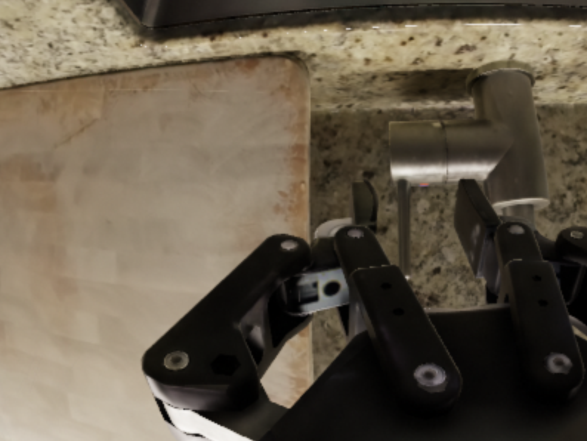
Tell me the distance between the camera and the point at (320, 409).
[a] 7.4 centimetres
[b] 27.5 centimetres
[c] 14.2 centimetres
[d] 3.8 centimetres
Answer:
[a]
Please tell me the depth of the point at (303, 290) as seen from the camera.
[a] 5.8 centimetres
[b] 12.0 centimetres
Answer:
[b]
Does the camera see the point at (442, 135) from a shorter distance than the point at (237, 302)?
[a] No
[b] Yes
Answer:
[a]
